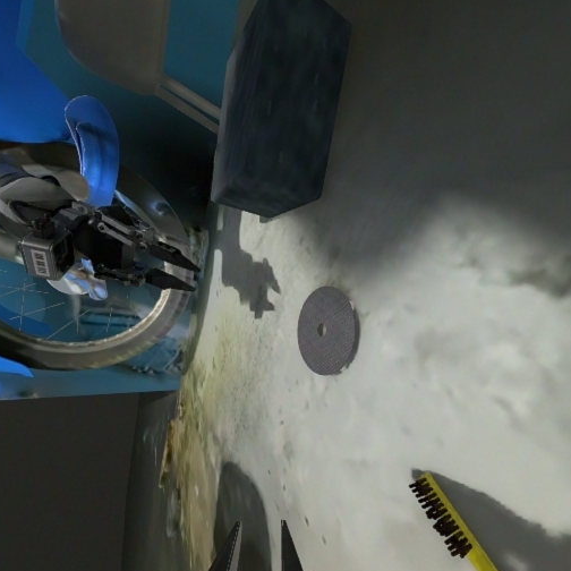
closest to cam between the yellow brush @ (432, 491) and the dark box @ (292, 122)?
Closer: the yellow brush

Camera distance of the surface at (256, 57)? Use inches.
About 12.6 inches from the camera.

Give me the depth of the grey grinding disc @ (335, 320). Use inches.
Roughly 11.3 inches from the viewpoint.

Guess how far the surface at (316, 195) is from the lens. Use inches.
Somewhere near 14.0 inches.

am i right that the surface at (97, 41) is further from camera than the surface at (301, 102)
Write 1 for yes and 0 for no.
1

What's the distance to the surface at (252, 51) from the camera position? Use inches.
Looks like 13.4 inches.

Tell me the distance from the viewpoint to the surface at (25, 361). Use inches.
23.7 inches from the camera.

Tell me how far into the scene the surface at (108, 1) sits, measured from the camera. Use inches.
Its depth is about 20.3 inches.

